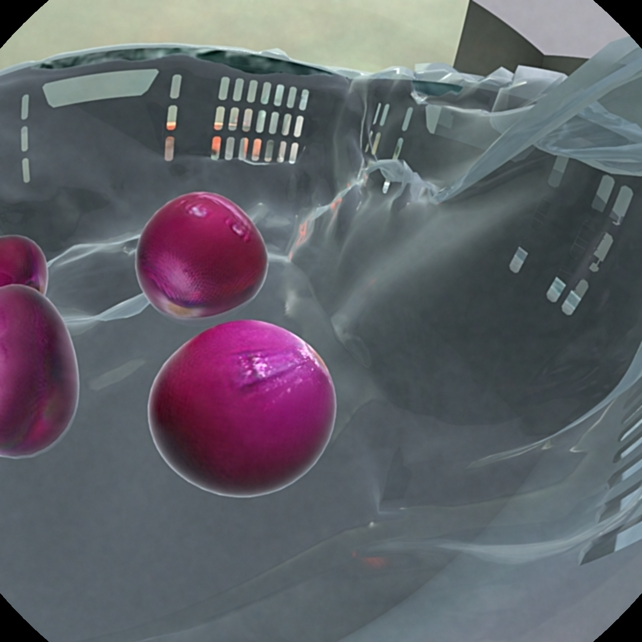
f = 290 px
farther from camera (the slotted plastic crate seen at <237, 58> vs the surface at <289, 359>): The slotted plastic crate seen at <237, 58>
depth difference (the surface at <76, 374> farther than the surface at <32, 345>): 2.9 cm
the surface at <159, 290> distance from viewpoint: 13.1 cm
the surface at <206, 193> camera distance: 14.9 cm
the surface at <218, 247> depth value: 13.8 cm
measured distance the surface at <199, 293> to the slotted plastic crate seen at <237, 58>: 25.2 cm
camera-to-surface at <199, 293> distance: 13.6 cm
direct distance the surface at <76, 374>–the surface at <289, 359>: 10.1 cm
